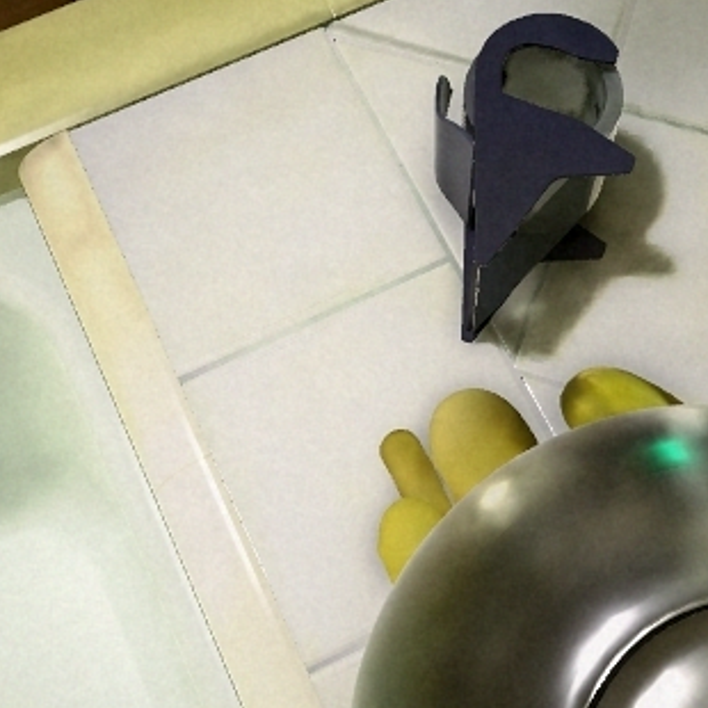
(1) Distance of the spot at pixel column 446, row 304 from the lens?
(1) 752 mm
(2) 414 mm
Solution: 2
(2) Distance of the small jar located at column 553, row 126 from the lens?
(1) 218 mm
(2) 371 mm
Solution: 2
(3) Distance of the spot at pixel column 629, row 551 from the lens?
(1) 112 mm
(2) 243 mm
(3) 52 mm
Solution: 2
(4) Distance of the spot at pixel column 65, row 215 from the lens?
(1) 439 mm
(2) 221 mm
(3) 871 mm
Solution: 1
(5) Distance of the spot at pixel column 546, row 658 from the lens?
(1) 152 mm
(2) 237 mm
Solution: 2
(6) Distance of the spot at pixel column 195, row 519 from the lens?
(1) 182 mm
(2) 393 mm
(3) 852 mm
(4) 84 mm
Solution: 2
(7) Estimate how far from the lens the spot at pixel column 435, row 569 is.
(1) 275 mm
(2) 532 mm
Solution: 1
